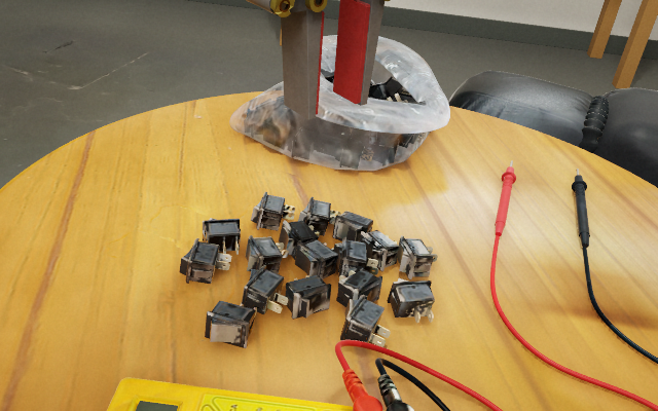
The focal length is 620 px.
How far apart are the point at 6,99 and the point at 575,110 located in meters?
1.633

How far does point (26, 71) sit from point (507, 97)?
1.749m

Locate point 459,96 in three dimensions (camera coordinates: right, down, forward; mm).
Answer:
(123, -103, 589)

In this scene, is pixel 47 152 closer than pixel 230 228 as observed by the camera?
No

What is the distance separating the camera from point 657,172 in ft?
1.664

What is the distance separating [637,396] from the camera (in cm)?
28.9

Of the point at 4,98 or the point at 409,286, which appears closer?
the point at 409,286

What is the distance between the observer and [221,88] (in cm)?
195.0

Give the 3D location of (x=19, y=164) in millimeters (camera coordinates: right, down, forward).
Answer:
(-724, -95, 1455)

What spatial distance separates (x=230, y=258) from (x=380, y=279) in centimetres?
8.3

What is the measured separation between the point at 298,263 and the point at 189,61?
1907 mm

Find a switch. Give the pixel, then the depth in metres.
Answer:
(225,236), 0.346 metres

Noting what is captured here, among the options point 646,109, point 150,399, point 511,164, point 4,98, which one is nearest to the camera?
point 150,399

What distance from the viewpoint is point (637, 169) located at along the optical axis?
1.691ft

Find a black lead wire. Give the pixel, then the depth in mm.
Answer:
(626, 338), 322 mm

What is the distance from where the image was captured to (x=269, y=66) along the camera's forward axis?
2.157 metres

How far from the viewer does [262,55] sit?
7.334ft

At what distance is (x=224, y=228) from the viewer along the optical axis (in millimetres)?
350

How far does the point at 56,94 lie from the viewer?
1.796 m
